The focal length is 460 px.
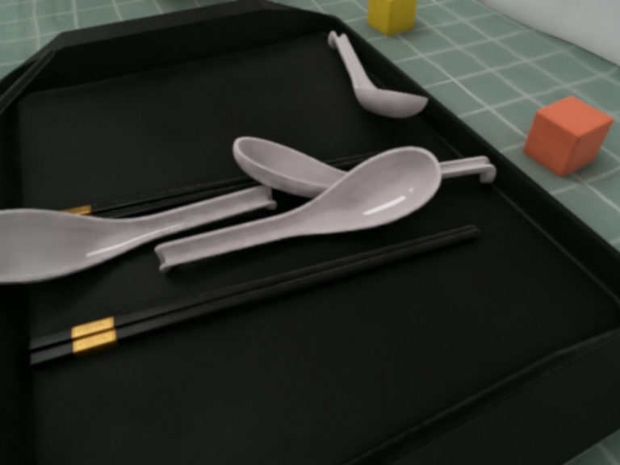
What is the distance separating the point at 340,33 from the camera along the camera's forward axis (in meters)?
0.416

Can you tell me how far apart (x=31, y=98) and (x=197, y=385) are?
0.953 feet

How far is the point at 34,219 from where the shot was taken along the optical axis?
0.242m

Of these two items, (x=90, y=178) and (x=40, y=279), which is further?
(x=90, y=178)

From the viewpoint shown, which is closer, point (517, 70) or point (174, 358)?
point (174, 358)

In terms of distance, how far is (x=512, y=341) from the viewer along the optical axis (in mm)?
210

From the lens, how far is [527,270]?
0.238m

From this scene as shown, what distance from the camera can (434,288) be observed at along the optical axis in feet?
0.762

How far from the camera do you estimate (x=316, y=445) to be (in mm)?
183

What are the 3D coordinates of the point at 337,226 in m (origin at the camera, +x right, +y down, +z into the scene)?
(0.016, -0.003, 0.260)

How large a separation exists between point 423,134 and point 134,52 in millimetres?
246

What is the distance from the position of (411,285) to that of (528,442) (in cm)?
9.4

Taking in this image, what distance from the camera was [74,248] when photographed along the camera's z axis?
0.827 ft

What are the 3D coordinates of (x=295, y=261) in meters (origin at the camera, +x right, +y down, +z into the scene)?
(-0.007, 0.015, 0.248)

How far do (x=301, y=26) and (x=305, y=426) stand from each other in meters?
0.362

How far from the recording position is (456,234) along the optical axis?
0.252m

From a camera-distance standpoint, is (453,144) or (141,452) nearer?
(141,452)
